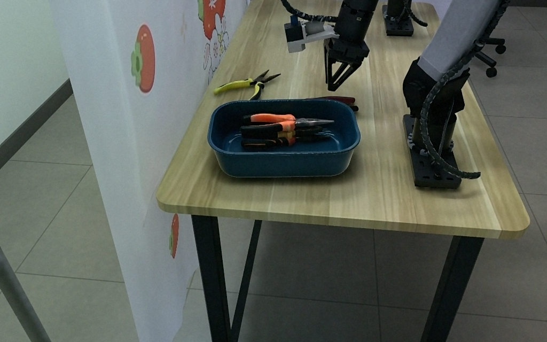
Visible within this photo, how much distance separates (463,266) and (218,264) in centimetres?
42.1

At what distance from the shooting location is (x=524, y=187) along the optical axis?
6.150 ft

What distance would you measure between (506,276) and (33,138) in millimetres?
2084

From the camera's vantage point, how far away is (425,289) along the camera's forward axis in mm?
1485

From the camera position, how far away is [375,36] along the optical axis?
1216 mm

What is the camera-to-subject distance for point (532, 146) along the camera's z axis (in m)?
2.10

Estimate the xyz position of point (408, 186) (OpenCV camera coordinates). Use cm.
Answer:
(21.1, 2.4, 72.9)

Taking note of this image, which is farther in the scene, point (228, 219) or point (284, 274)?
point (228, 219)

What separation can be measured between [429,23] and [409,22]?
0.251 feet

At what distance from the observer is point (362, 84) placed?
3.285 feet

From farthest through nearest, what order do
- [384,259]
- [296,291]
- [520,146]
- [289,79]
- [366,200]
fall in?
1. [520,146]
2. [384,259]
3. [296,291]
4. [289,79]
5. [366,200]

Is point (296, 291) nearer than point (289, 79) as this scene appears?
No

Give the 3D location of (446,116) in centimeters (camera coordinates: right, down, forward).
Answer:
(27.3, -8.5, 73.3)

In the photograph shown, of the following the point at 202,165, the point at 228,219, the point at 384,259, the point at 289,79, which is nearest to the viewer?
the point at 202,165

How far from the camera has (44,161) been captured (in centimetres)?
206.4

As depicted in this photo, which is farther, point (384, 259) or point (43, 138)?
point (43, 138)

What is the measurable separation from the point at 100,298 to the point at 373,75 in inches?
42.51

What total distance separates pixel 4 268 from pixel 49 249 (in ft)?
3.86

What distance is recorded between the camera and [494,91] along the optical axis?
8.246ft

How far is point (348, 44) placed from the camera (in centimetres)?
79.2

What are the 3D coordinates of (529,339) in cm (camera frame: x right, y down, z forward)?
(73.6, 48.4, 134.1)

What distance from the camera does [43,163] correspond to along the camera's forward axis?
80.78 inches

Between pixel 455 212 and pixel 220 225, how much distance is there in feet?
3.79
